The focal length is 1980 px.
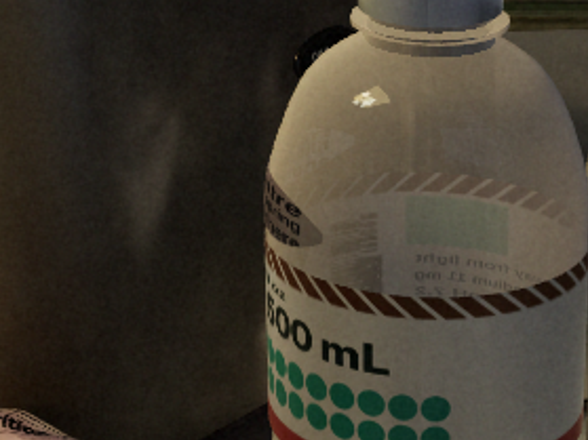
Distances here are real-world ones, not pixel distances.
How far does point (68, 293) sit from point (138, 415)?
42mm

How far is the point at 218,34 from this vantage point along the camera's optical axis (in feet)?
1.719

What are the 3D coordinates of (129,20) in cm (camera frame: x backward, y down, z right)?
(-49.9, -5.0, -4.1)

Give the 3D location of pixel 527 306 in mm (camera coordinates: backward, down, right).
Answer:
(-363, 16, 43)

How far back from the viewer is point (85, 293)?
504 mm

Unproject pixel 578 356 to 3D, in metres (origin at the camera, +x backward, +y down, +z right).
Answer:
(-0.382, 0.027, 0.055)

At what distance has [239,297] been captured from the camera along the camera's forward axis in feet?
1.784

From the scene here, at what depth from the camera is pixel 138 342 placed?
0.517 metres

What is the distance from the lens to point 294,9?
0.548 meters

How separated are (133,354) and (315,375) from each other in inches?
5.96

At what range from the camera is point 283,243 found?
37.1 centimetres

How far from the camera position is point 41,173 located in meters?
0.492

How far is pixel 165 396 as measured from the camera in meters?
0.529

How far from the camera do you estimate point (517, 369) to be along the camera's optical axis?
36.7 cm

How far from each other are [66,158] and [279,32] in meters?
0.081
